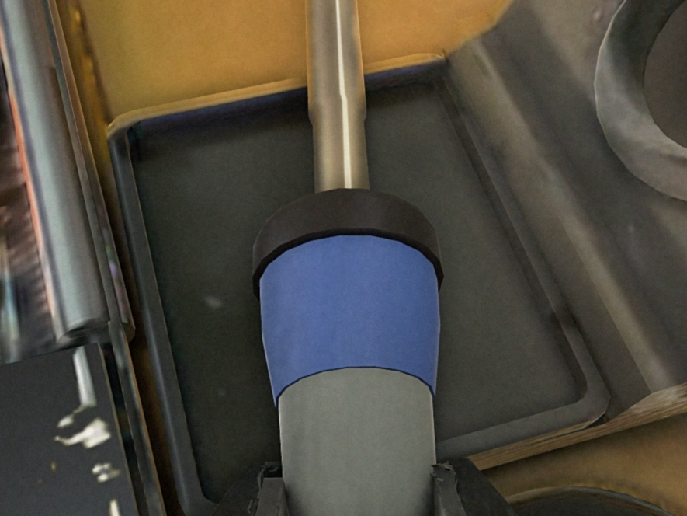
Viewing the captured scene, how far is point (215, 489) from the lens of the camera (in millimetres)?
111

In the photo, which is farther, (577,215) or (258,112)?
(258,112)

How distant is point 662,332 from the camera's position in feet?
0.366

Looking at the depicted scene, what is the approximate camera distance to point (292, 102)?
0.472 ft

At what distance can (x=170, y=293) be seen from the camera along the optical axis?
12.5 cm

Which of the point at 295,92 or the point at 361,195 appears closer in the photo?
the point at 361,195

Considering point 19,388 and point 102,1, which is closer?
point 19,388

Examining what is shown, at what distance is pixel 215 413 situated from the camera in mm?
116

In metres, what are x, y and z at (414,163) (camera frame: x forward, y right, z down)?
(0.140, 0.012, -0.017)

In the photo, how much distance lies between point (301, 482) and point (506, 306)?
5.2 cm

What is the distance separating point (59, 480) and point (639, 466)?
86mm

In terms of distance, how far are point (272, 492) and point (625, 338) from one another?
0.054 meters

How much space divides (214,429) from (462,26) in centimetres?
8.0

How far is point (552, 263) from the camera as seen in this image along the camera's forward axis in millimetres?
125

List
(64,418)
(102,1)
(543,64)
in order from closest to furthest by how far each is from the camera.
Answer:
(64,418)
(543,64)
(102,1)

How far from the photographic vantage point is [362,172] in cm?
11.8

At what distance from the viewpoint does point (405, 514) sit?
8.6 cm

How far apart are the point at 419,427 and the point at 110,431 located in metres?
0.045

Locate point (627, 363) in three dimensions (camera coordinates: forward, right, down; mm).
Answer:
(112, 39, 15)

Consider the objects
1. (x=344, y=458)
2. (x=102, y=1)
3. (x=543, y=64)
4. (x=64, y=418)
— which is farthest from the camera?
(x=102, y=1)

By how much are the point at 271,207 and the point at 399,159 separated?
0.97 inches

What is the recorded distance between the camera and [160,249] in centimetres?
12.9

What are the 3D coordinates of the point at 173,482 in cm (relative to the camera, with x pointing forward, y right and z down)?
(12.0, -2.6, 3.4)
